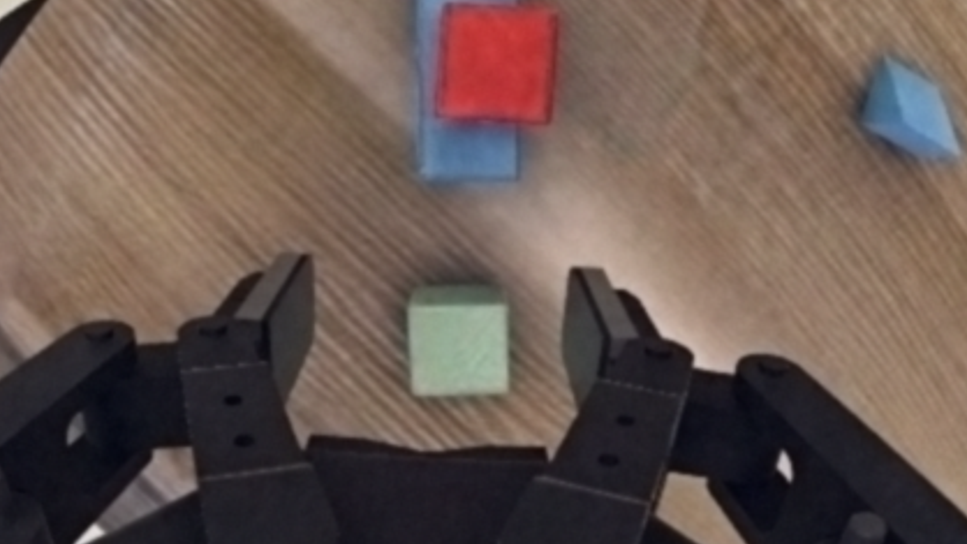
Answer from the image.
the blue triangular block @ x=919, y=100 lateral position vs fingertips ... Right by 17cm.
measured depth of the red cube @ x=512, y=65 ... 17cm.
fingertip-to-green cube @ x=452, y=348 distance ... 6cm.
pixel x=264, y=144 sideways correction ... Left by 6cm.
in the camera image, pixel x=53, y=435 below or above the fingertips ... Below.
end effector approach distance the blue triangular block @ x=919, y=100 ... 8cm.
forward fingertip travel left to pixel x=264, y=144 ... 9cm.
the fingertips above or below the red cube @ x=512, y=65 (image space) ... Below.
